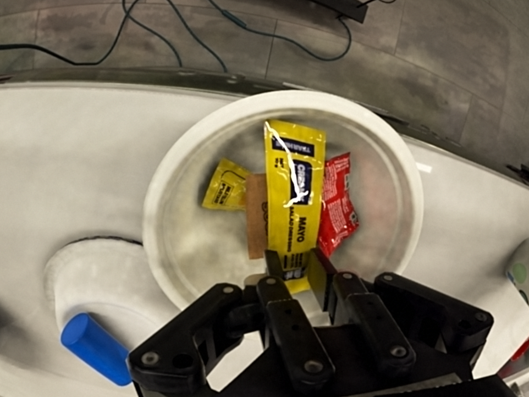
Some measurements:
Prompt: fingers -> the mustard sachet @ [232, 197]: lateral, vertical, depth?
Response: 3.4 centimetres to the left, then 3.7 centimetres up, then 1.6 centimetres forward

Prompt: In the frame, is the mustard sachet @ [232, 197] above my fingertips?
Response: yes

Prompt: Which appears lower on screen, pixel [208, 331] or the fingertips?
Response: pixel [208, 331]

